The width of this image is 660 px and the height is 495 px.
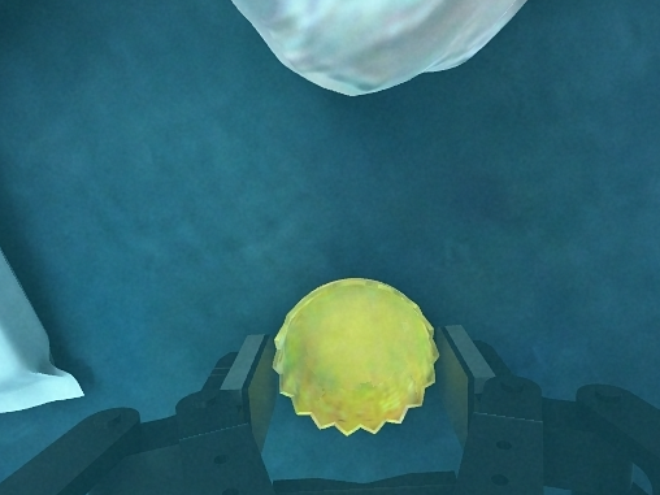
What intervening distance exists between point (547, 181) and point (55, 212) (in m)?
0.154

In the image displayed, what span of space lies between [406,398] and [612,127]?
0.105 meters

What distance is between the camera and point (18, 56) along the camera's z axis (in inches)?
6.11

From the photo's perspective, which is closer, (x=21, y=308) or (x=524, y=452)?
(x=524, y=452)

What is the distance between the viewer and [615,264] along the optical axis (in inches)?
6.47

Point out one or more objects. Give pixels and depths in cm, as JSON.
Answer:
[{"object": "yellow scalloped cup", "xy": [337, 378], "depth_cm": 16.8}]

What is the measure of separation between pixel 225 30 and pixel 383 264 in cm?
8.5

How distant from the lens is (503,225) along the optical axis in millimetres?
162

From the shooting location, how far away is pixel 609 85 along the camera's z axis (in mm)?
152

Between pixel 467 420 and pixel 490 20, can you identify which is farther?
pixel 467 420

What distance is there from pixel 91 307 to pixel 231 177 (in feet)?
0.207

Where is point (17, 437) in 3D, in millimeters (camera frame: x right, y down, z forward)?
(-107, 65, 182)

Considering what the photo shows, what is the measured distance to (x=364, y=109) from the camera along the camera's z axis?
15.6 centimetres

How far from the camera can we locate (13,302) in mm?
156

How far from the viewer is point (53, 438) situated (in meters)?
0.182

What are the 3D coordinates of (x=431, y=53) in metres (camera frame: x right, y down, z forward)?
(0.020, -0.037, 0.099)

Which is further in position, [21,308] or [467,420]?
[21,308]

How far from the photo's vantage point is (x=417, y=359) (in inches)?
6.24
